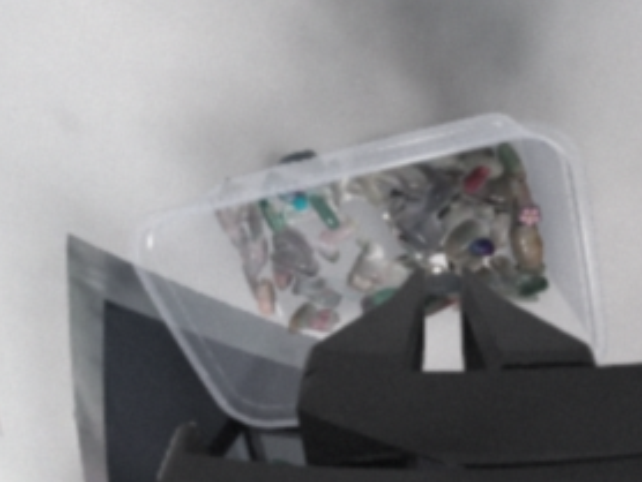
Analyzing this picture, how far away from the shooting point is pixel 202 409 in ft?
1.100

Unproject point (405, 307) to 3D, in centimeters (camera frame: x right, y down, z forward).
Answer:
(2.0, 1.6, 13.5)

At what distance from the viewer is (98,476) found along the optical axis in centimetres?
42.0

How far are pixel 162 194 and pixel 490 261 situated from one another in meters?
0.151

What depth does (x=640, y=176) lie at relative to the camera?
0.205 meters

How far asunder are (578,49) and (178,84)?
0.528ft

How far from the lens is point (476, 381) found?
98 millimetres

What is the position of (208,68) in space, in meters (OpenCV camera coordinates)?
(-0.047, -0.069, 0.221)

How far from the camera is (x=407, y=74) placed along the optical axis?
206 millimetres

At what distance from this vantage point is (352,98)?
8.47 inches

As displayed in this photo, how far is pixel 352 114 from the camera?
0.717ft

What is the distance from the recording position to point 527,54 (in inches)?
7.51

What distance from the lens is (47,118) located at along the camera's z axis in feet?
0.825

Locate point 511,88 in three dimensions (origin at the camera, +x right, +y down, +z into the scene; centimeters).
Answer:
(7.1, -5.8, 19.9)
